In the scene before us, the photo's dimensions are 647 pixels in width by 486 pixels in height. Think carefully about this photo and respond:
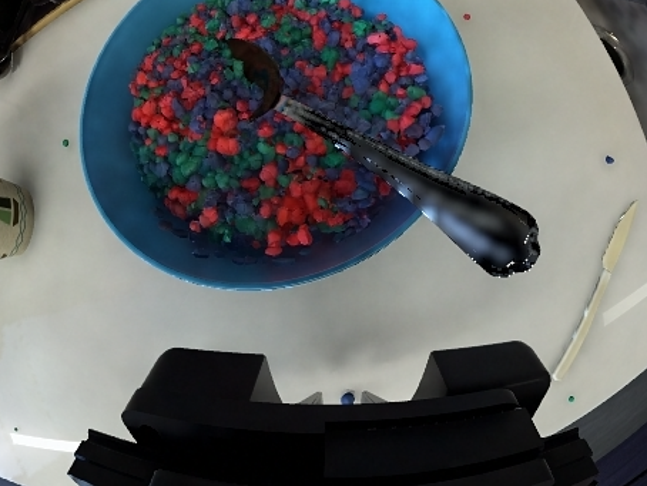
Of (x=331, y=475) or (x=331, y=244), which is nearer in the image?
(x=331, y=475)

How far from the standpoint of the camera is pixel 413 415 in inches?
1.49

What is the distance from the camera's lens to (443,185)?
0.10m

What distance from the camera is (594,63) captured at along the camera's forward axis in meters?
0.17

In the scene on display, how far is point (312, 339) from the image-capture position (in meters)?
0.17

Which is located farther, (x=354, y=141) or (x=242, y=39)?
(x=242, y=39)

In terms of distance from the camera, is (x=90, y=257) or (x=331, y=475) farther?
(x=90, y=257)

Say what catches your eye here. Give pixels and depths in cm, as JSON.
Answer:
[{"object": "plastic knife", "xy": [627, 218], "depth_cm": 16.4}, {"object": "metal spoon", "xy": [513, 233], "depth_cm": 8.9}, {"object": "blue bowl", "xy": [103, 153], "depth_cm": 12.6}]

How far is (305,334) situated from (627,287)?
0.23m

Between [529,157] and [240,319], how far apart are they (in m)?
0.20

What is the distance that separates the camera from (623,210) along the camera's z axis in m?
0.17

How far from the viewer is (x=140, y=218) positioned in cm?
12.8

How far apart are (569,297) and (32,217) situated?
1.273ft

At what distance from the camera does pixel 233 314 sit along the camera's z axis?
176mm

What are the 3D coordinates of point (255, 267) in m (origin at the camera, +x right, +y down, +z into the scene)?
(-0.026, 0.010, 0.125)

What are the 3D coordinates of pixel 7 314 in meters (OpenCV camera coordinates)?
(-0.273, 0.066, 0.184)

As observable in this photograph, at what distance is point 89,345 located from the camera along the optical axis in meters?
0.18

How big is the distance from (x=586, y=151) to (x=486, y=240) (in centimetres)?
16.6
